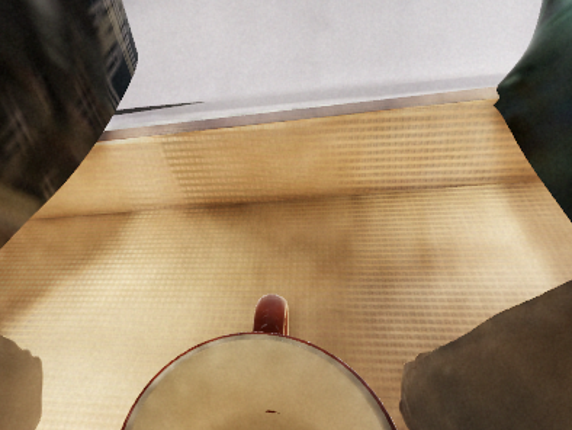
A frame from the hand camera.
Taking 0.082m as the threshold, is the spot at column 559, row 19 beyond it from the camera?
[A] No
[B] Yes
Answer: B
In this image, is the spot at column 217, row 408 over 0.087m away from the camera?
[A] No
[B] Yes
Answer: B
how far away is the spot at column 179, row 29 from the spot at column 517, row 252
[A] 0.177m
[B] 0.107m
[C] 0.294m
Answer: C
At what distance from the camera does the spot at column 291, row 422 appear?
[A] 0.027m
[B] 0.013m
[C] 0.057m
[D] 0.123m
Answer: D
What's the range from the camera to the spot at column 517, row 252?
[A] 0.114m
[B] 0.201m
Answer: B
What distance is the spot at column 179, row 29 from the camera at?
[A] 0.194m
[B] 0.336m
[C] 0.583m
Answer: B
